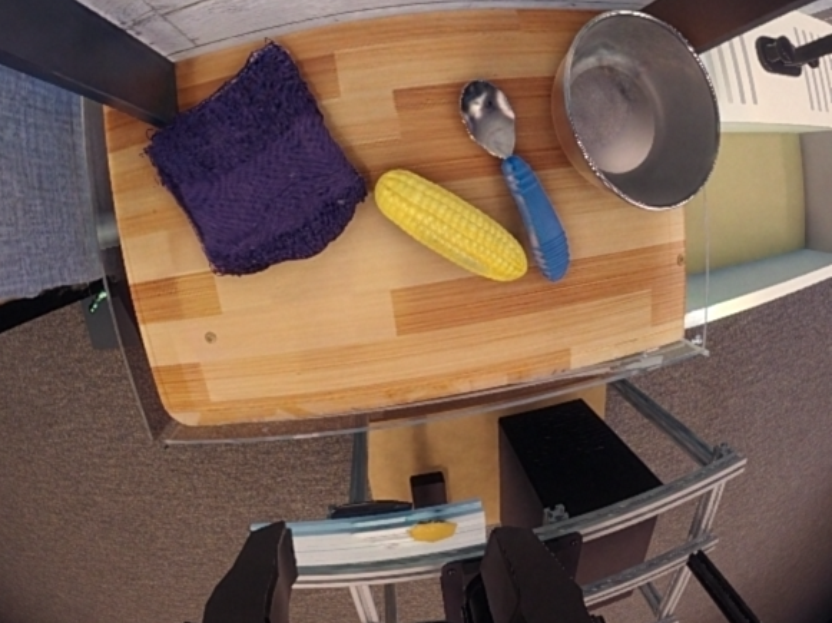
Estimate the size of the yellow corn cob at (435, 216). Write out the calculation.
Actual size ≈ 9.4 cm
Edges: (378, 182), (525, 271)
Size in the image = √((525 − 378)² + (271 − 182)²) = 172 px
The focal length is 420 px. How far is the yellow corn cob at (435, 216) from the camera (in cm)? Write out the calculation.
Distance from the camera = focal length × actual size ÷ size in the image = 420 × 9.4 ÷ 172 = 23.0 cm
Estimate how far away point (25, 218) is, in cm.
19.3
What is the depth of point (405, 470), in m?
0.665
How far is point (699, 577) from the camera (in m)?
0.283
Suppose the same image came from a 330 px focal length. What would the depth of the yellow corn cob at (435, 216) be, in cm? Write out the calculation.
Distance from the camera = focal length × actual size ÷ size in the image = 330 × 9.4 ÷ 172 = 18.0 cm
